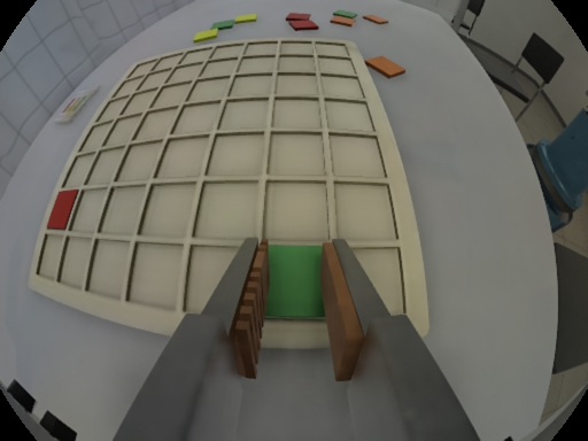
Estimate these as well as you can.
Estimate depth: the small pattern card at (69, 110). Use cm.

It's roughly 14.1 centimeters from the lens.

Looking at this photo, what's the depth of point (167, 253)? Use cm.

Close to 8.5 centimeters.

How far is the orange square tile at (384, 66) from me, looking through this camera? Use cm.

Roughly 14.3 centimeters from the viewpoint.

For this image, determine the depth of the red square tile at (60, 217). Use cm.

About 8.7 centimeters.

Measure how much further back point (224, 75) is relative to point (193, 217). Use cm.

I'd say 4.3 centimeters.

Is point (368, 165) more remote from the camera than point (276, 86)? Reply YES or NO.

NO

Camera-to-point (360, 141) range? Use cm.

It's about 10.9 centimeters away.

